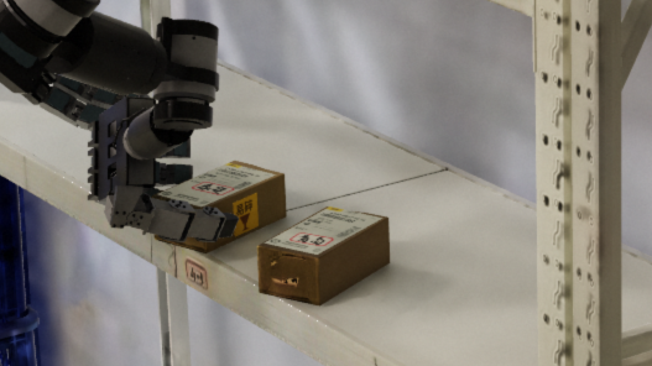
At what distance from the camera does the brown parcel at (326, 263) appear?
Along the camera's viewing axis, the brown parcel at (326, 263) is 10.0ft out.
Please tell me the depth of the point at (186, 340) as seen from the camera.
Judging by eye, the point at (186, 340) is 13.7ft from the camera.
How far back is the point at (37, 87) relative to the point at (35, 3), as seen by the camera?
The distance from the camera to the point at (37, 87) exceeds that to the point at (35, 3) by 2.7ft.
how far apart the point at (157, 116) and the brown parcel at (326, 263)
Going straight from the point at (157, 116) to the brown parcel at (326, 263) covers 0.9ft.
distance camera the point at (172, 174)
From the viewpoint of this photo, the point at (172, 174) is 10.9ft away.
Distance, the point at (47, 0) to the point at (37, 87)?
The straight-line distance between the point at (47, 0) and the point at (37, 87) is 2.7ft.
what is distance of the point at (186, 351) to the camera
From where the picture was taken, the point at (186, 351) is about 13.7ft away.
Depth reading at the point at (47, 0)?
The distance from the camera to the point at (47, 0) is 8.8ft.
